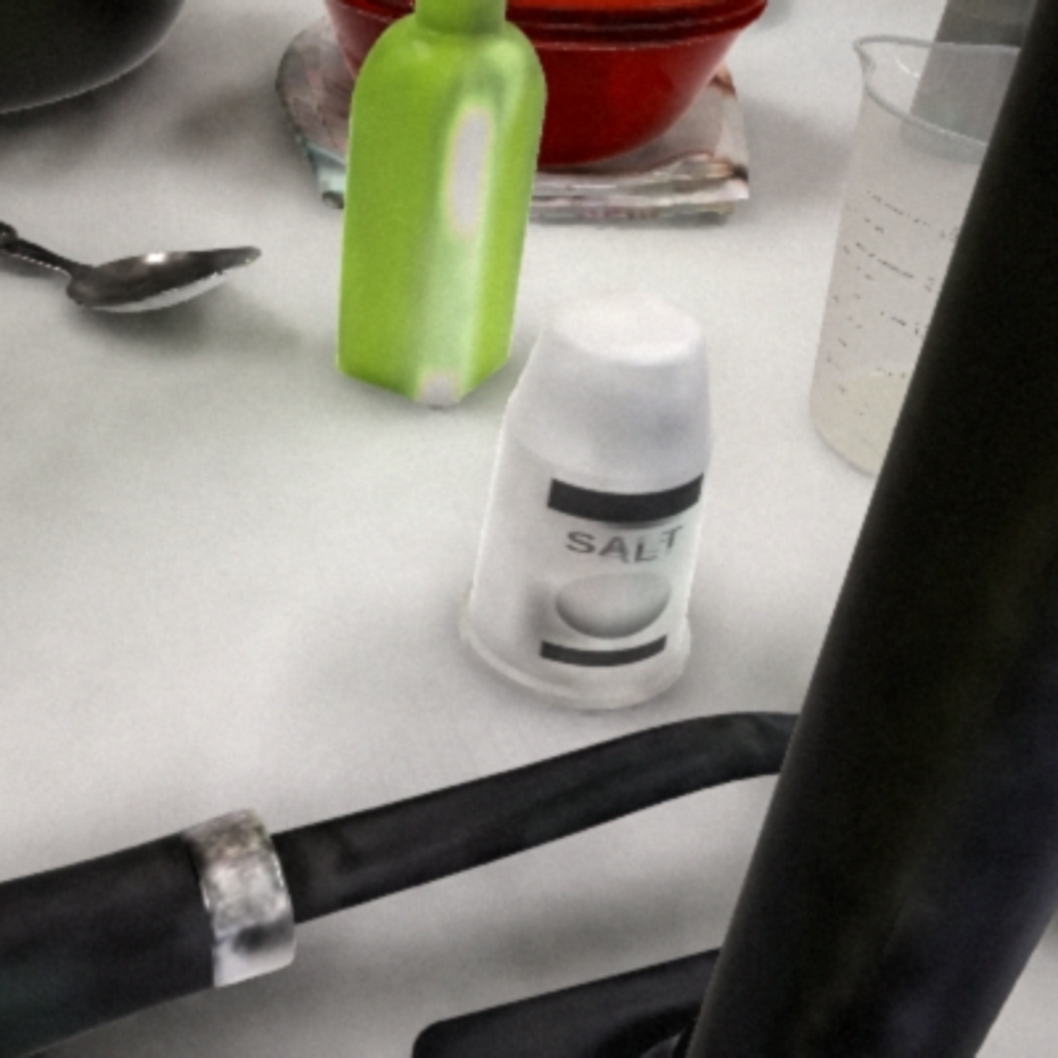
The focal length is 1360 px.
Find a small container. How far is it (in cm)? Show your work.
Location: (607, 461)
Endpoints: (564, 705), (617, 288)
Size in the image = sqrt((617 - 564)^2 + (705 - 288)^2) = 420 px
True size ≈ 7.8 cm
Distance = focal length * true size / size in the image = 1360 * 7.8 / 420 = 25.3 cm
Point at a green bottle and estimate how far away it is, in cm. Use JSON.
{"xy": [445, 160], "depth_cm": 30.9}
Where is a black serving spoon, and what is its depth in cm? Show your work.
Location: (231, 879)
Endpoints: (146, 841), (189, 996)
Size in the image = sqrt((189 - 146)^2 + (996 - 841)^2) = 161 px
True size ≈ 2.2 cm
Distance = focal length * true size / size in the image = 1360 * 2.2 / 161 = 18.6 cm
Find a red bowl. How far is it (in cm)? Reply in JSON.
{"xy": [681, 25], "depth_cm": 41.9}
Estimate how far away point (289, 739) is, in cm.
24.8
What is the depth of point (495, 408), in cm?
34.7
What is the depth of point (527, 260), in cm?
42.1
